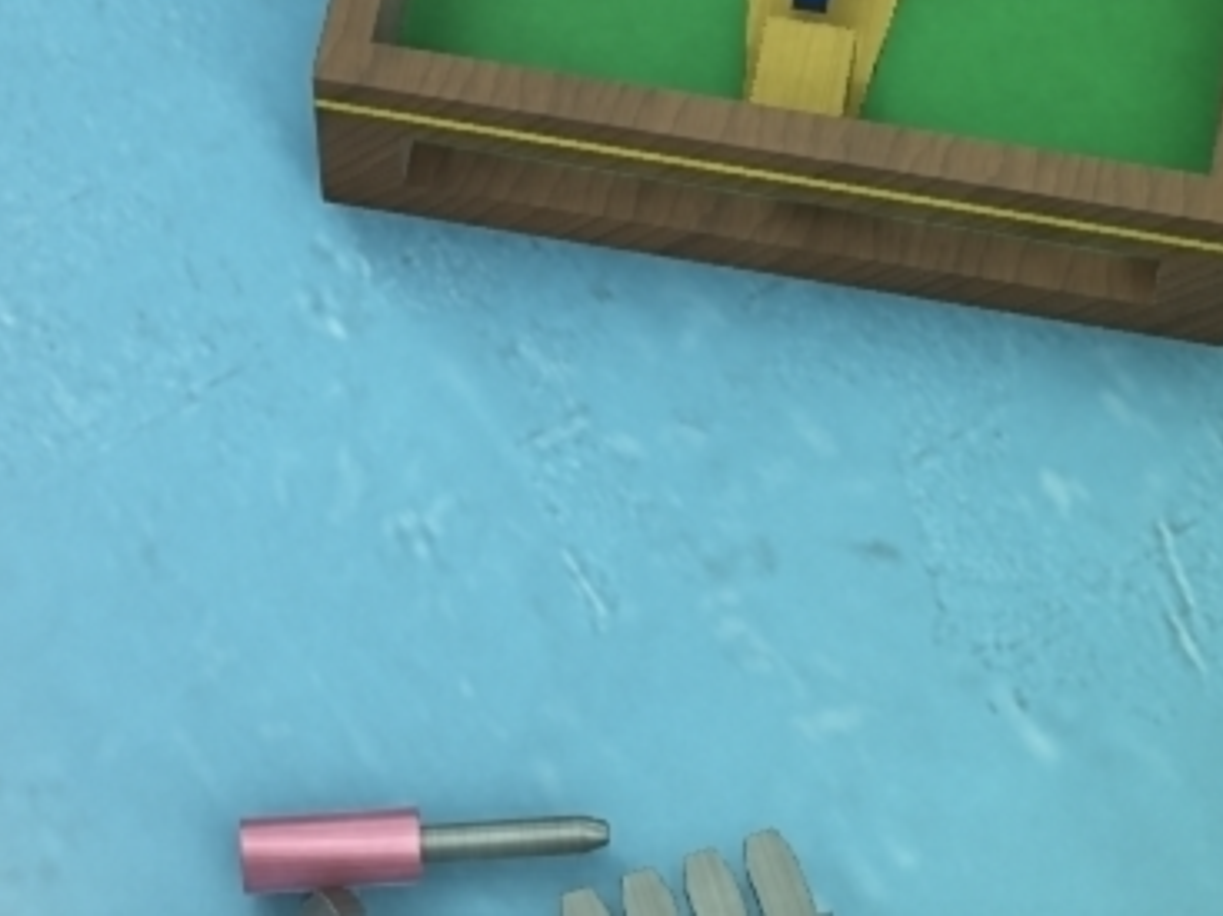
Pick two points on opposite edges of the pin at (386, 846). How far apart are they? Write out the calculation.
Actual size ≈ 5.7 cm
Edges: (240, 856), (609, 832)
Apparent size = √((609 − 240)² + (856 − 832)²) = 370 px
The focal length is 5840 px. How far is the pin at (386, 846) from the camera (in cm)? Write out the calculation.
Depth = focal length × actual size ÷ apparent size = 5840 × 5.7 ÷ 370 = 90.0 cm
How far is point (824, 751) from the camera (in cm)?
91.2
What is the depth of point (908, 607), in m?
0.923
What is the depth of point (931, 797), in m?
0.908
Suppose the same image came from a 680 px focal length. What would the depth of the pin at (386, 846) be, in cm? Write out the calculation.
Depth = focal length × actual size ÷ apparent size = 680 × 5.7 ÷ 370 = 10.5 cm
